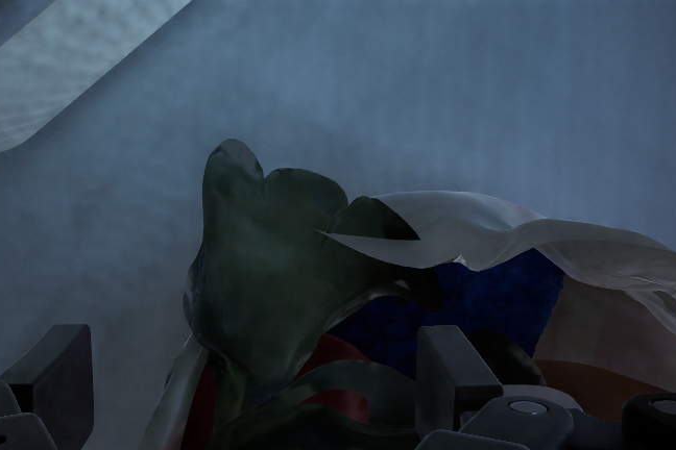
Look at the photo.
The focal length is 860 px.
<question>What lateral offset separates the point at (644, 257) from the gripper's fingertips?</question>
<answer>9.1 cm to the right.</answer>
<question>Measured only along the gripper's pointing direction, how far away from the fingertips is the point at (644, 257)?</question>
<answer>3.7 cm.</answer>
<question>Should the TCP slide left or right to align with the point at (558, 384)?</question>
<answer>Right.</answer>
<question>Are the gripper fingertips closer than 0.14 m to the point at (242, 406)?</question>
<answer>Yes.</answer>
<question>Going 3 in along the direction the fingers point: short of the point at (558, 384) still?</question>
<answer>Yes.</answer>
